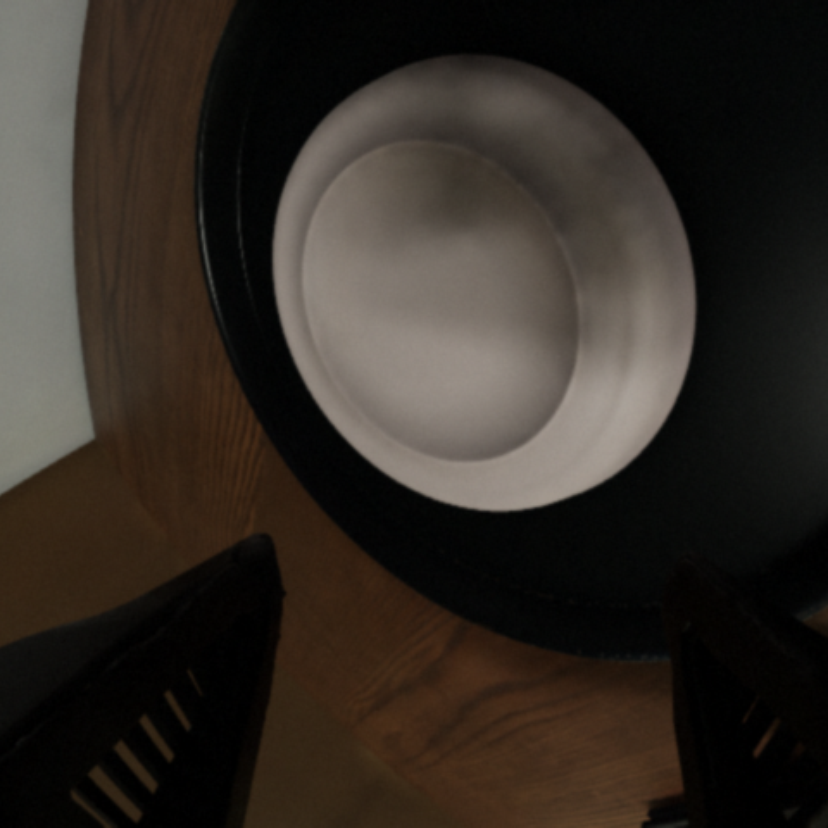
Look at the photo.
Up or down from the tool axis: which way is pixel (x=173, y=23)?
up
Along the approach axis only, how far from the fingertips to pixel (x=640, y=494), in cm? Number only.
11.2
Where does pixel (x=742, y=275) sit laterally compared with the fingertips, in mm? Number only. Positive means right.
82
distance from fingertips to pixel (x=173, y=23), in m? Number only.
0.370
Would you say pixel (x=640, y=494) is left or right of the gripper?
right
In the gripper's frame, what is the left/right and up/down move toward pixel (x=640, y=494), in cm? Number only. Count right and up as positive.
[6.2, -6.4]
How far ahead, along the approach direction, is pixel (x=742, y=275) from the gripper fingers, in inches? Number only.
3.8
